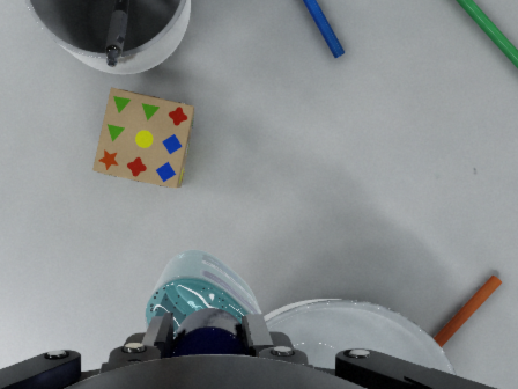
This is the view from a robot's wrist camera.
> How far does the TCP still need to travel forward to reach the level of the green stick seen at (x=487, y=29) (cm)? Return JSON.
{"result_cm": 22.2}
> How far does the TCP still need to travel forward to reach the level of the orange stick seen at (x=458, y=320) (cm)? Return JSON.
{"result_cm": 22.2}
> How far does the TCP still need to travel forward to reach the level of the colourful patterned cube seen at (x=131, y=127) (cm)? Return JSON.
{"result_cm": 17.1}
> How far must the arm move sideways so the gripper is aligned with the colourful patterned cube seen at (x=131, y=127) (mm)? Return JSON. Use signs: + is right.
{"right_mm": -49}
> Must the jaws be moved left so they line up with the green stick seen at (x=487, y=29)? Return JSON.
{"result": false}
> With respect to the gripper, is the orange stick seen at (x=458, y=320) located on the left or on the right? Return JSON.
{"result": "right"}
